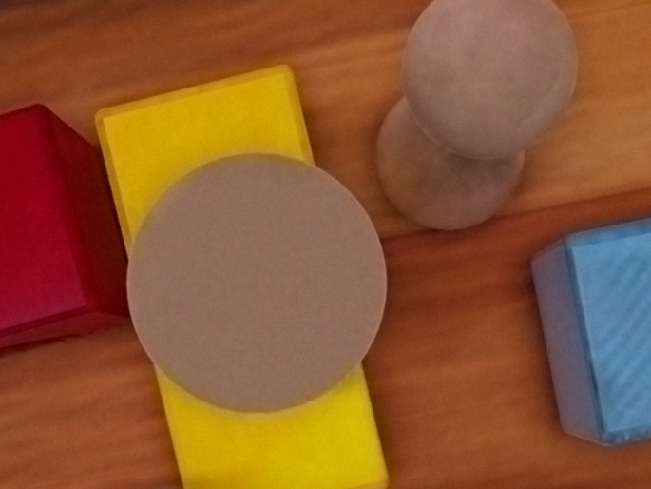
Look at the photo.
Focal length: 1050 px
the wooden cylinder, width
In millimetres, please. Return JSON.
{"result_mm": 28}

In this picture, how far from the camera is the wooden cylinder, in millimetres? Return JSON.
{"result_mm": 115}

